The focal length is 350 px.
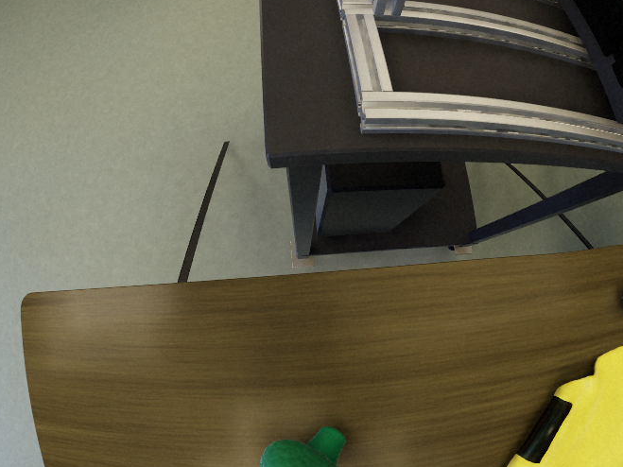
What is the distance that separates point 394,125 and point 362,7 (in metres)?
0.101

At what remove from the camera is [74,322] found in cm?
18.4

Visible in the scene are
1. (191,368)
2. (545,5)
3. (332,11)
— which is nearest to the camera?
(191,368)

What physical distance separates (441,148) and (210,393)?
0.685ft

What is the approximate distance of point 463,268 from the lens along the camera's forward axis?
0.197 metres

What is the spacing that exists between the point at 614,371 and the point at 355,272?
0.755ft

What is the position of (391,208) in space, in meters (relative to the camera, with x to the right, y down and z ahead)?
(0.133, -0.043, 0.565)

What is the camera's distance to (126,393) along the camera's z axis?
0.177 meters

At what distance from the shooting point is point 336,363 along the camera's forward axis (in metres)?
0.185

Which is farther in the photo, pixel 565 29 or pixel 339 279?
pixel 565 29

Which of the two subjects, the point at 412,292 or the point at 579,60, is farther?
the point at 579,60

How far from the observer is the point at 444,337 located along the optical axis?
0.189m

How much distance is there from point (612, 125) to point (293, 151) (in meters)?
0.260

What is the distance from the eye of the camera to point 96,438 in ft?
0.555

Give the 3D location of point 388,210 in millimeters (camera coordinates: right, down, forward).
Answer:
(129, -40, 577)

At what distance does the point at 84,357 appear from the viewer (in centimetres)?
18.0

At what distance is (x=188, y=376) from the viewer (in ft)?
0.593

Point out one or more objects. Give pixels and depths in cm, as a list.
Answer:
- yellow cloth (606,435): 17.3 cm
